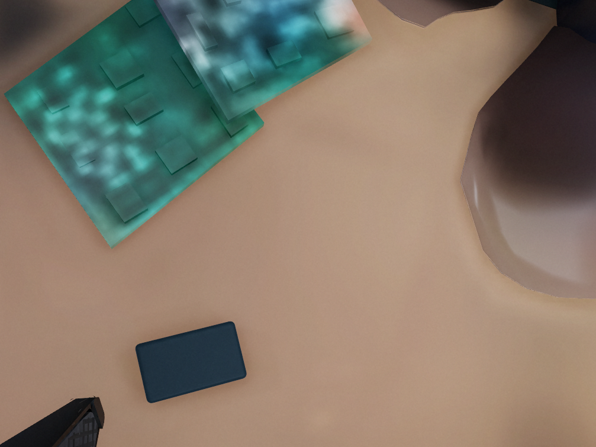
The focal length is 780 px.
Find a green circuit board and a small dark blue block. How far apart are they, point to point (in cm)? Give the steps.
Green circuit board: pixel (113, 90), depth ≈ 16.5 cm
Small dark blue block: pixel (203, 351), depth ≈ 15.6 cm
Gap across the image ≈ 5.8 cm
Depth gap = 16.5 − 15.6 = 0.9 cm
Total distance = √(gap across the image² + depth gap²) = √(5.8² + 0.9²) = 5.9 cm
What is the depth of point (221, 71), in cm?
16.7
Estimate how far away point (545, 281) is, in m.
0.175
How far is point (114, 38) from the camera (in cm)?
16.7
